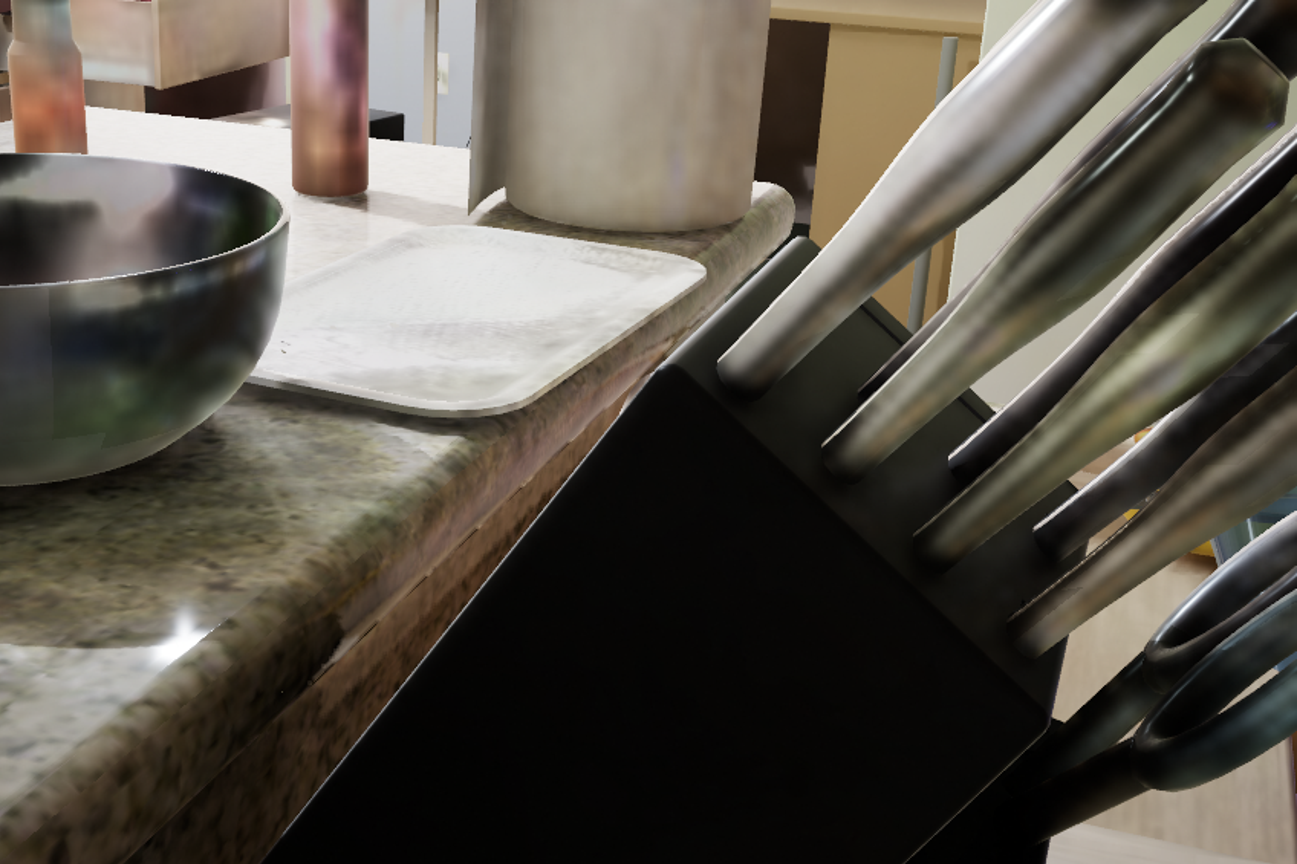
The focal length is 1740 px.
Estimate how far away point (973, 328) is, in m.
0.342
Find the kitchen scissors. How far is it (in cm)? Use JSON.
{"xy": [1189, 673], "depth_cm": 37.6}
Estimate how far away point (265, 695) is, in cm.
47.1
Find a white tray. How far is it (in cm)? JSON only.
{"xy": [458, 352], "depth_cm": 69.1}
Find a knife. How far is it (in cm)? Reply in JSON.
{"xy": [1259, 272], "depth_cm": 31.6}
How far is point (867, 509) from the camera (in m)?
0.364
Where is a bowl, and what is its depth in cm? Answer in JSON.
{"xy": [172, 291], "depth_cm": 52.0}
